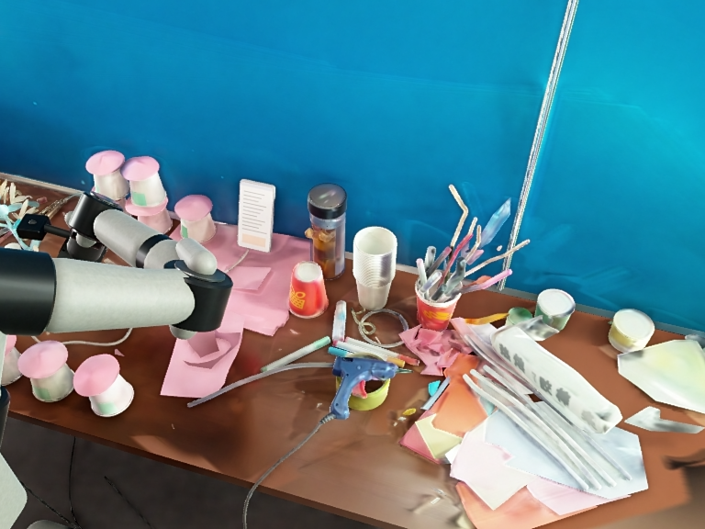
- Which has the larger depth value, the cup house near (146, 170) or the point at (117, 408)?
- the cup house near (146, 170)
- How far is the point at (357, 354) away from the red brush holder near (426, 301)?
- about 0.5 ft
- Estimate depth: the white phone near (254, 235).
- about 4.6 ft
